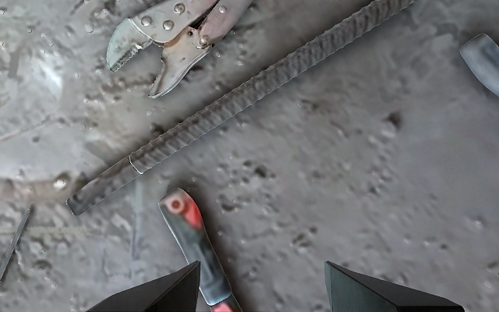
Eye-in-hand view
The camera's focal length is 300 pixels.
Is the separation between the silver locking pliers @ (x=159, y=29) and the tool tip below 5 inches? no
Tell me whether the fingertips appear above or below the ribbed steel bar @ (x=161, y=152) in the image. below
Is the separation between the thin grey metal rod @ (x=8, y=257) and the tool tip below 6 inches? no
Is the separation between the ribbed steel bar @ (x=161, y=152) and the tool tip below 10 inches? yes
